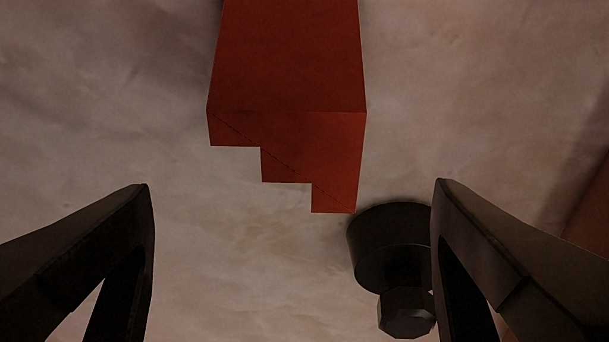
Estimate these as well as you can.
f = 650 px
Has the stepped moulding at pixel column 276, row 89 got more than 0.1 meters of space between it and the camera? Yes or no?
Yes
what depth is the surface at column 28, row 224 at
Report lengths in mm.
That's 287 millimeters.
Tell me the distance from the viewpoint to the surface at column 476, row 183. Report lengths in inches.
The camera is 10.3 inches from the surface at column 476, row 183.
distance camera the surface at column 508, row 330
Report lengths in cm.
Maybe 34.4 centimeters.
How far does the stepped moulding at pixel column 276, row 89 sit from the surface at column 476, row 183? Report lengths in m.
Just about 0.125 meters.
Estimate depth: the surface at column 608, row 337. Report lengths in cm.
It's roughly 6.9 centimeters from the lens.
